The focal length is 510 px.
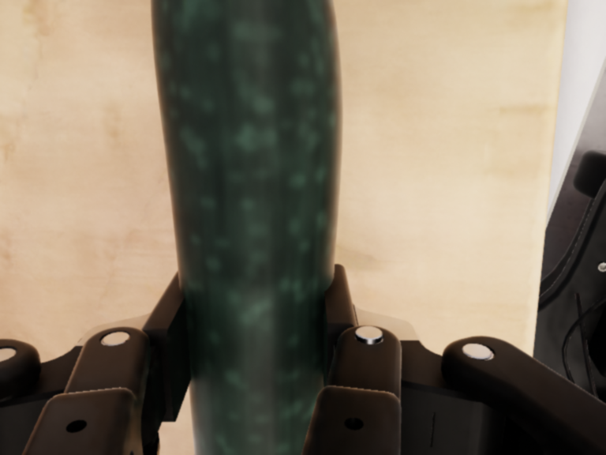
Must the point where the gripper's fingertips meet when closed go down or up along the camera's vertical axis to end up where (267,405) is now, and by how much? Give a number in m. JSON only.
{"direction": "down", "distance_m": 0.021}

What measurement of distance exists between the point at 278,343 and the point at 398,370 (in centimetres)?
3.5

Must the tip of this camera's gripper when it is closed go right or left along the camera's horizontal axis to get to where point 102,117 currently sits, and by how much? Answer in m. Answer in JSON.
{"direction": "left", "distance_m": 0.071}

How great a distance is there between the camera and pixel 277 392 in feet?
0.383

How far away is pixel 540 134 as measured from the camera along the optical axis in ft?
0.576

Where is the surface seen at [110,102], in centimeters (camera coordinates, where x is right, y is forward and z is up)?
(-7.8, 20.7, 5.1)

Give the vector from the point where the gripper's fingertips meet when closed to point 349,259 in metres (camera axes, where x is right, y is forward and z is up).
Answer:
(0.030, 0.061, 0.007)

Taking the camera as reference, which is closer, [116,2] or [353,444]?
[353,444]

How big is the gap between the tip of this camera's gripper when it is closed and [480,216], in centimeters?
9.2

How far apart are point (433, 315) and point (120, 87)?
0.154 m

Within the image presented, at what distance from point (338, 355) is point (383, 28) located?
0.129 m

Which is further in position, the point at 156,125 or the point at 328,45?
the point at 156,125

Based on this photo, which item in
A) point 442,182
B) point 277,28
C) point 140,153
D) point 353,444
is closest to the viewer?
point 353,444

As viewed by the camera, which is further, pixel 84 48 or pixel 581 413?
pixel 84 48

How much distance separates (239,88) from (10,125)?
0.558ft

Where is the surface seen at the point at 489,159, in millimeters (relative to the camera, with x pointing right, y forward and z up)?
(66, 181, 24)

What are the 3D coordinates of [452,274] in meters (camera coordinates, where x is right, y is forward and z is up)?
(0.057, 0.195, -0.018)

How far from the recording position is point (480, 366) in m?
0.084

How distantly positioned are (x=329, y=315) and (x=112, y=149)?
0.145 meters

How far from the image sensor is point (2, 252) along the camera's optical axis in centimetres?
24.0

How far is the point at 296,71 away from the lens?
0.098 metres

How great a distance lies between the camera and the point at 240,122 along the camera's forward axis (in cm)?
9.8

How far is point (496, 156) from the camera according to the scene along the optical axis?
18.1 centimetres

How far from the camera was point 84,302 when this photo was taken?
0.237 meters

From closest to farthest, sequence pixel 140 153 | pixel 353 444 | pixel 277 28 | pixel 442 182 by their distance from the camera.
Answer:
pixel 353 444
pixel 277 28
pixel 442 182
pixel 140 153

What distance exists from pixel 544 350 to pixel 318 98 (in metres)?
0.509

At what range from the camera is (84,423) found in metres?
0.067
